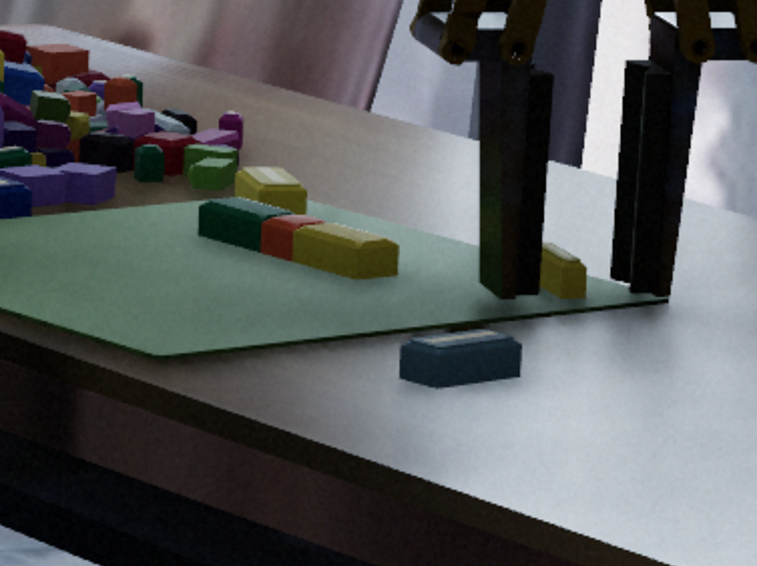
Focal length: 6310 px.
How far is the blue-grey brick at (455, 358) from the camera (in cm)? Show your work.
Real size ≈ 3.6 cm
Edges: (400, 366), (521, 350)
Size in the image = √((521 − 400)² + (366 − 350)²) = 122 px
Depth = focal length × real size / size in the image = 6310 × 3.6 / 122 = 186.2 cm
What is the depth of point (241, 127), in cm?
213.6
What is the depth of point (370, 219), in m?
2.006
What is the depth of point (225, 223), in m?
1.954
